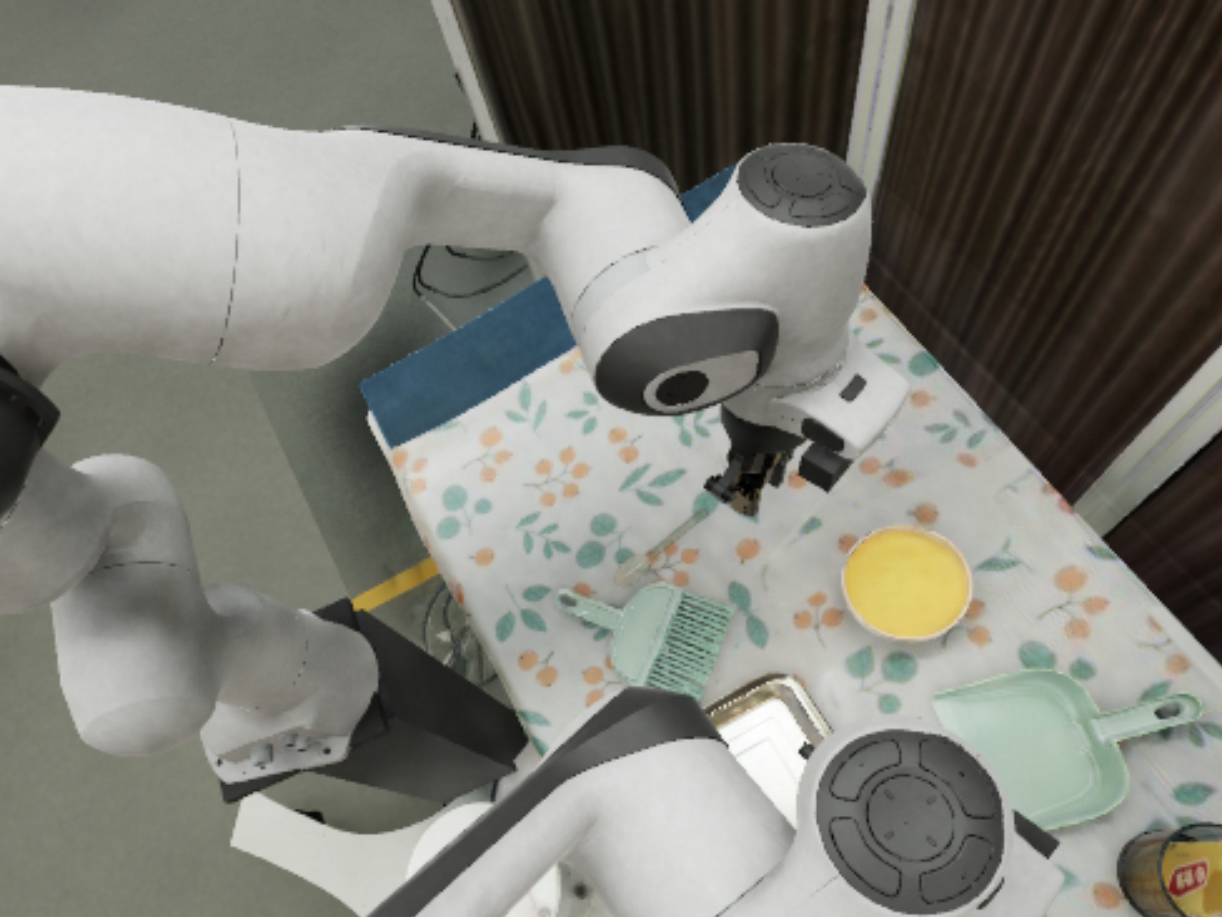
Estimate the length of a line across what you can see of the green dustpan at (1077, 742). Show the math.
True size ≈ 12.7 cm
Edge pixels: (1058, 671), (1098, 816)
Size in pixels = √((1098 − 1058)² + (816 − 671)²) = 150 px
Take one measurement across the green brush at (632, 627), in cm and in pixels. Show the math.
True size ≈ 18.5 cm
Edge pixels: (556, 599), (715, 658)
Size in pixels = √((715 − 556)² + (658 − 599)²) = 170 px
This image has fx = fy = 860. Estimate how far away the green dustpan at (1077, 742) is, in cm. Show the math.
Distance = focal length × true size / size in pixels = 860 × 12.7 / 150 = 72.8 cm
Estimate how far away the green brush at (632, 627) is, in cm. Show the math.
Distance = focal length × true size / size in pixels = 860 × 18.5 / 170 = 93.6 cm
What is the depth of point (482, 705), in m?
1.409
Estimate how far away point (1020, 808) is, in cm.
77.8
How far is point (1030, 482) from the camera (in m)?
0.884
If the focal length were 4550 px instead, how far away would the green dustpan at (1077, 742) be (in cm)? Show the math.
Distance = focal length × true size / size in pixels = 4550 × 12.7 / 150 = 385.2 cm
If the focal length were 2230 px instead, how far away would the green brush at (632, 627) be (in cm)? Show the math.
Distance = focal length × true size / size in pixels = 2230 × 18.5 / 170 = 242.7 cm
